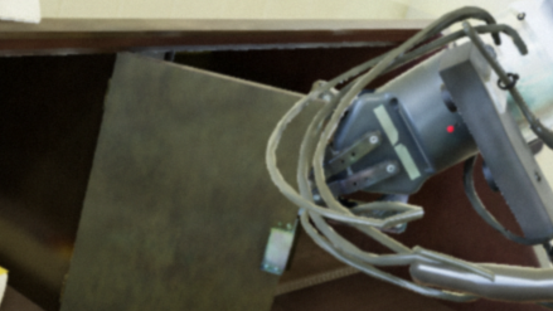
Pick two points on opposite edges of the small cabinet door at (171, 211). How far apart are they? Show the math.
True size ≈ 15.4 cm
Endpoints: (85, 191), (293, 241)
Size in pixels = √((293 - 85)² + (241 - 191)²) = 214 px
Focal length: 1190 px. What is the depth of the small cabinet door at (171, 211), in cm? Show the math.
Depth = focal length · true size / size in pixels = 1190 · 15.4 / 214 = 85.6 cm
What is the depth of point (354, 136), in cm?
84.7
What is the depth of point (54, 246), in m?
0.909
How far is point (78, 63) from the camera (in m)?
0.871
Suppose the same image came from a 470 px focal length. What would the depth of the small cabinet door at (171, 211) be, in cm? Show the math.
Depth = focal length · true size / size in pixels = 470 · 15.4 / 214 = 33.8 cm
